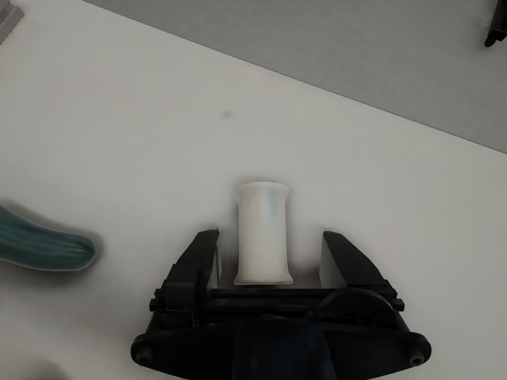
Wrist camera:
Input: Left of the end effector or right of it, where's the point at (93, 106)?
Output: left
Input: My fingers vs the point at (120, 137): how far apart, left to right?
Output: 9.4 cm left
Input: what in-plane offset gets the end effector aligned with the point at (106, 84) in the wrist cam view
Output: 10.9 cm left and 8.2 cm up
Input: What vertical jog, in the gripper's frame, puts the fingertips in line with the point at (93, 106)?
Output: 6.8 cm up
Input: how much up/down does the arm need to go, in the gripper's frame, to face the point at (120, 137) straight on
Output: 5.0 cm up
Input: I'd like the distance from the camera to the point at (120, 137).
Output: 19.4 cm
